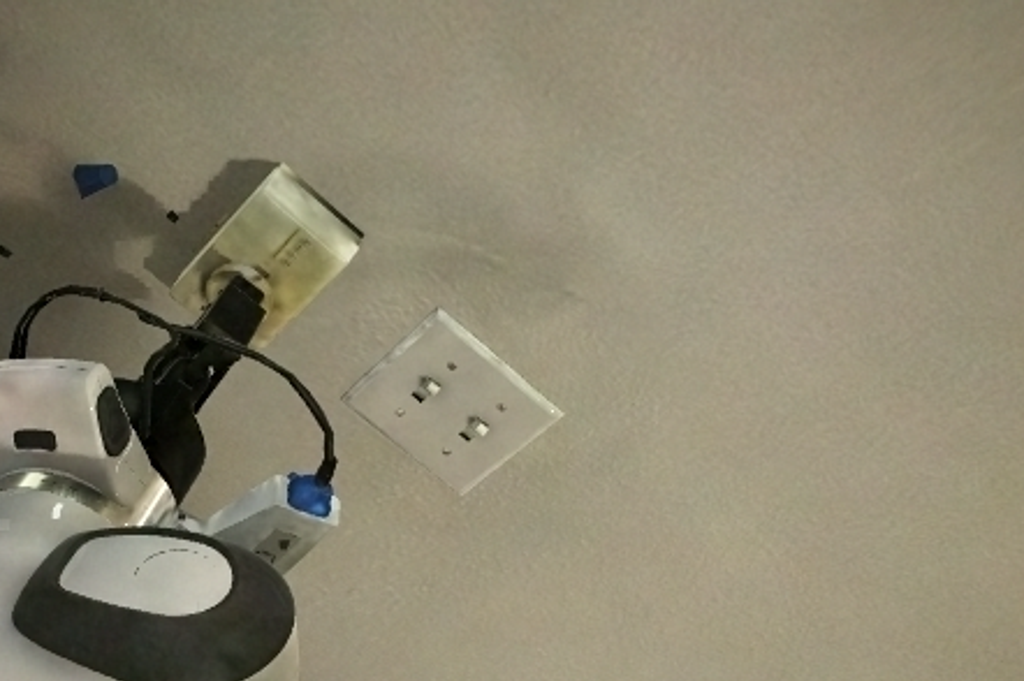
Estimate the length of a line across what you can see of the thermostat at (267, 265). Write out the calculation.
Actual size ≈ 7.1 cm
Opposite edges: (222, 225), (308, 301)
Size in the image = √((308 − 222)² + (301 − 225)²) = 115 px
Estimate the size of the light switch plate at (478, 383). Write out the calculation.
Actual size ≈ 11.6 cm
Opposite edges: (389, 352), (510, 456)
Size in the image = √((510 − 389)² + (456 − 352)²) = 160 px
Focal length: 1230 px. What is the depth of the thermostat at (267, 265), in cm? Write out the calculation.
Depth = focal length × actual size / size in the image = 1230 × 7.1 / 115 = 75.9 cm
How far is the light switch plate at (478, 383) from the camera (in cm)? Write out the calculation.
Depth = focal length × actual size / size in the image = 1230 × 11.6 / 160 = 89.2 cm
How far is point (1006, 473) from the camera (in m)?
0.833
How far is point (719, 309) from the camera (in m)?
0.795
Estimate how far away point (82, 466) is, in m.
0.574
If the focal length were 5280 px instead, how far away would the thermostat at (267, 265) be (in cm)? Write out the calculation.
Depth = focal length × actual size / size in the image = 5280 × 7.1 / 115 = 326.0 cm
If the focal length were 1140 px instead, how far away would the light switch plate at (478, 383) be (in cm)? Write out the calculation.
Depth = focal length × actual size / size in the image = 1140 × 11.6 / 160 = 82.7 cm
